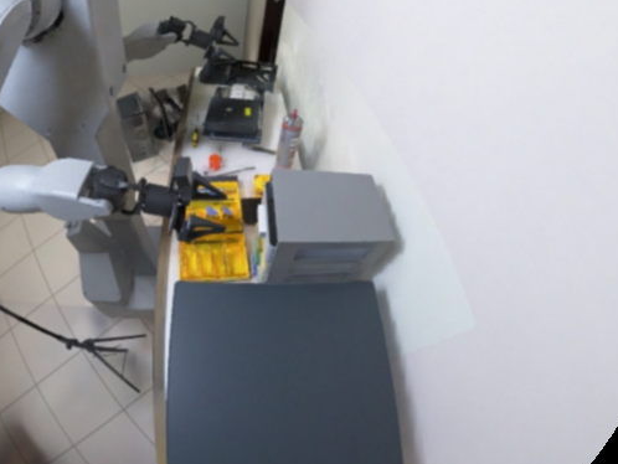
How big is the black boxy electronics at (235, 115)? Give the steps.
Physical size: about 16.1 cm
Endpoints: (207, 113), (260, 118)
Size in the image = sqrt((260 - 207)^2 + (118 - 113)^2) = 53 px
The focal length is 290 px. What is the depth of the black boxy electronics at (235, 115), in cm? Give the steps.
Depth = focal length * physical size / size in the image = 290 * 16.1 / 53 = 88.1 cm
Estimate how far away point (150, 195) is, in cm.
46.3
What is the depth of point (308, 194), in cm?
45.0
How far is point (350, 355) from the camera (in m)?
0.389
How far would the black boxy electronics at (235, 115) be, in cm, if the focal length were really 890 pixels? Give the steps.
Depth = focal length * physical size / size in the image = 890 * 16.1 / 53 = 270.4 cm
